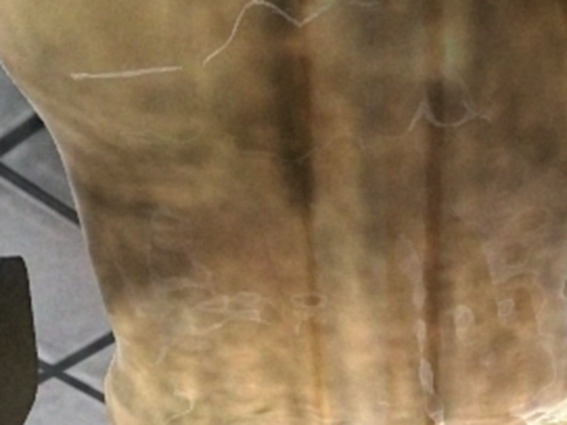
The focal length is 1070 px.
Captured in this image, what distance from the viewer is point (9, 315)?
0.14m

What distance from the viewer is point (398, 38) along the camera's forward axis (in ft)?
0.37

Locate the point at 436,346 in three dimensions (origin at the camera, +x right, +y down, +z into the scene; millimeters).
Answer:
(22, 19, 155)

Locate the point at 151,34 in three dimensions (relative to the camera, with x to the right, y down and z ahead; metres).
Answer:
(-0.015, -0.020, 0.118)

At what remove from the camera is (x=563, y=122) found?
0.13 m

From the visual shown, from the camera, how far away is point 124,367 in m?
0.17

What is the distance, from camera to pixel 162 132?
123mm

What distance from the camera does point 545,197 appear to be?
0.443 ft

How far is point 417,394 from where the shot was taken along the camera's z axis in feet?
0.53

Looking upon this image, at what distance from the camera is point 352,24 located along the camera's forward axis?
0.11 metres
